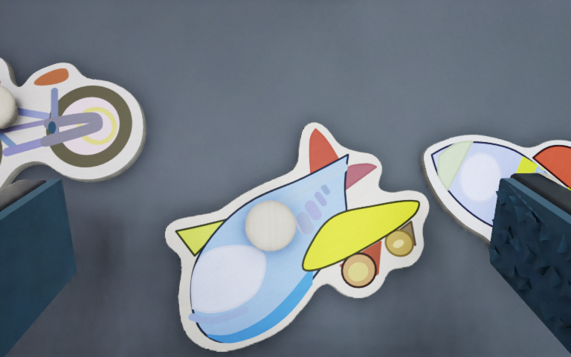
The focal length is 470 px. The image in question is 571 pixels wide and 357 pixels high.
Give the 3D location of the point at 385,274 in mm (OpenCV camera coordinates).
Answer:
(28, 27, 132)

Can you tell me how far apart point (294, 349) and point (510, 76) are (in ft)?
0.348

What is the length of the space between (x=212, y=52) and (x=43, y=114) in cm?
5.4

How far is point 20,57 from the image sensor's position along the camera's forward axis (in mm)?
149

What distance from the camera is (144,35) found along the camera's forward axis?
0.151 meters

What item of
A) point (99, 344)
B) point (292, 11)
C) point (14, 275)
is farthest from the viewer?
point (292, 11)

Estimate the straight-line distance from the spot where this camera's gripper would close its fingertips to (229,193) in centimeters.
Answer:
4.8

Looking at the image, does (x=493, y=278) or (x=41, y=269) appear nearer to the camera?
(x=41, y=269)

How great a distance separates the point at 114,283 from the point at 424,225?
91 millimetres

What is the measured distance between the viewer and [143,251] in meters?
0.136

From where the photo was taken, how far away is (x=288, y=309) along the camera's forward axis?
130mm

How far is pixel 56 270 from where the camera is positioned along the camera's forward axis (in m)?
0.088

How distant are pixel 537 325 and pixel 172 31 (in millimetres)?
140

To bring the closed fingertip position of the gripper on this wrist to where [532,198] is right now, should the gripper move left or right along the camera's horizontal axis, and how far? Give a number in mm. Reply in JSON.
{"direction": "right", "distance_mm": 43}

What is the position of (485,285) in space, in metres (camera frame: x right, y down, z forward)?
(0.057, 0.031, 0.134)

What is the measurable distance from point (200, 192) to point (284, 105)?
0.037m

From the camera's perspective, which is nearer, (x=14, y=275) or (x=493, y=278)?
(x=14, y=275)

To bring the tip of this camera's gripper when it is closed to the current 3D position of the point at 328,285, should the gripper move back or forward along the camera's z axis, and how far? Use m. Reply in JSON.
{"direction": "forward", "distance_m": 0.040}

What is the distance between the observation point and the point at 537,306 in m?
0.078

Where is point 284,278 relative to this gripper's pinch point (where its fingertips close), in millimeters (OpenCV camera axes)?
(1, 19, 37)

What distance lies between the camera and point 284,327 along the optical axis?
0.129 meters

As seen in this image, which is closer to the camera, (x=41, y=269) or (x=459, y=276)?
(x=41, y=269)

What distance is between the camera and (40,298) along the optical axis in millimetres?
82

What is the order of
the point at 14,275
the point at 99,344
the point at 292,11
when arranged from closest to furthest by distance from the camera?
the point at 14,275
the point at 99,344
the point at 292,11

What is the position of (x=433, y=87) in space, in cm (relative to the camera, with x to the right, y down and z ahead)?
(4.6, -2.8, 14.7)

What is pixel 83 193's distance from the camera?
14.0 cm

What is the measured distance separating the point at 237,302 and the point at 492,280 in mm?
73
